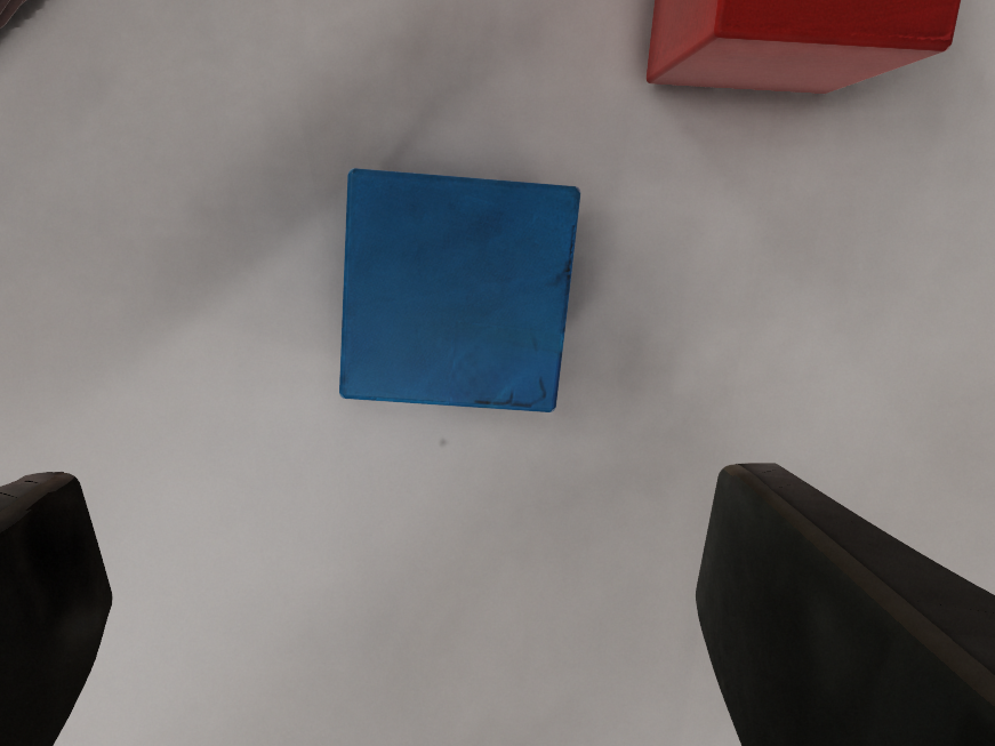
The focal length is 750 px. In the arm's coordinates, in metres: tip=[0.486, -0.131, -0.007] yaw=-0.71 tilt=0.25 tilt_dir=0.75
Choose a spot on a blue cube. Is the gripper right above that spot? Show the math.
Blue cube: at (462, 321)
Going straight down, the gripper lands at: (408, 397)
Gap right in the picture: about 0.013 m
Gap up in the picture: about 0.017 m
Picture right, in the arm's axes = (cos(yaw), sin(yaw)) = (cos(-0.71), sin(-0.71)) = (0.758, -0.652)
Picture up, in the arm's axes = (-sin(yaw), cos(yaw)) = (0.652, 0.758)
Move = gap right * picture right + gap up * picture up = 0.013 * (0.758, -0.652) + 0.017 * (0.652, 0.758) = (0.021, 0.004) m
New position = tip + move = (0.486, -0.131) + (0.021, 0.004) = (0.507, -0.127) m
Length of the move = sqrt(0.021^2 + 0.004^2) = 0.021 m
Lined up (within 0.02 m)? 0.021 >= 0.02, so no
